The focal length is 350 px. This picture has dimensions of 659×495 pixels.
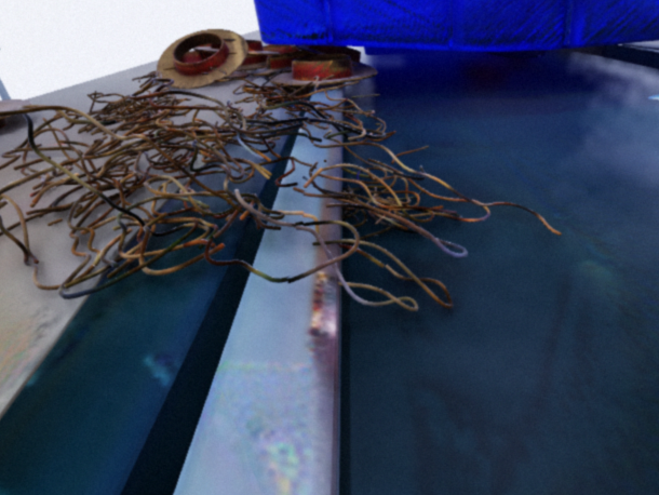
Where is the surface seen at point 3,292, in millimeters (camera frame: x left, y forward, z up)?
(126, 132, -17)

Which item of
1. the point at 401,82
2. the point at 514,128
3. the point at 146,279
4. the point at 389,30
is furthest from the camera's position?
the point at 401,82

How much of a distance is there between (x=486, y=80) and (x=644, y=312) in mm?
452

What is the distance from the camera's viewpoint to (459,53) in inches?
28.43

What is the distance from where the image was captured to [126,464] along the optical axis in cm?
8.1

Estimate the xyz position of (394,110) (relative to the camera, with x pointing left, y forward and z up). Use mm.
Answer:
(-73, 390, 155)

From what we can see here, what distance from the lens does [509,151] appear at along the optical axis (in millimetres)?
274

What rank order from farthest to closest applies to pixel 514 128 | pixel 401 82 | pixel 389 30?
pixel 401 82 > pixel 389 30 > pixel 514 128

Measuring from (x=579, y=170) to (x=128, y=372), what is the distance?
282mm

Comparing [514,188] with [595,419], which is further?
[514,188]

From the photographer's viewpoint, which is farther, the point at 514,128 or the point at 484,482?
the point at 514,128

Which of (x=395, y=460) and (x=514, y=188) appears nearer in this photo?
(x=395, y=460)

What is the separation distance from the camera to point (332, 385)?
0.098m

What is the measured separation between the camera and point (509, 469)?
0.316 feet

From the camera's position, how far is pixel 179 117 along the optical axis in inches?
13.30

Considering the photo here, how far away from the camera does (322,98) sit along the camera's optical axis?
1.166 ft

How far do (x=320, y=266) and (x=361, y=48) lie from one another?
3.178 feet

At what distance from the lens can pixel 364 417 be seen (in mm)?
109

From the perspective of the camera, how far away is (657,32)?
35.5 centimetres

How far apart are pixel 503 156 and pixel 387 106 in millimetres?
183

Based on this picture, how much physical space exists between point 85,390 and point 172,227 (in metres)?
0.086

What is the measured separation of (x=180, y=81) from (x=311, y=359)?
49.3cm

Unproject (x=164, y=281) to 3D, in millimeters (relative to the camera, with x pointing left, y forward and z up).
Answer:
(64, 134, -13)
